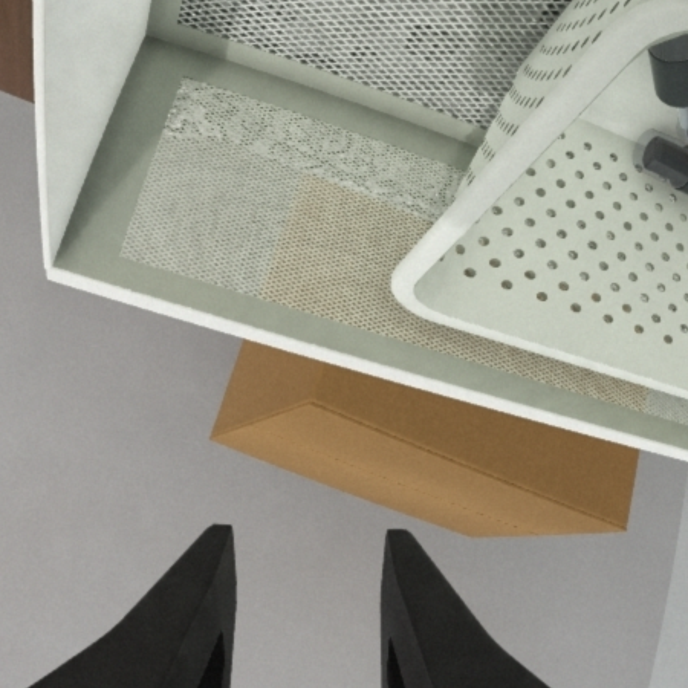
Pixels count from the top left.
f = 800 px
- Depth-wise, which is further back, the white perforated basket located at (607,58) or the surface at (11,349)? Reply in plain English.
- The surface at (11,349) is further.
- Depth-wise, which is further back, the surface at (612,419) or the surface at (263,349)? Reply in plain English.
- The surface at (263,349) is further.
- Depth-wise, which is further back, the surface at (494,445) or the surface at (543,81)? Reply in plain English.
- The surface at (494,445) is further.
- Camera distance of the surface at (107,329)? (in millimetres) Reply in plain English.
- The camera is 875 mm from the surface at (107,329).
- Along the viewing direction, how far away is the surface at (136,387)? (in millimetres) Reply in plain English.
- It's 869 mm away.
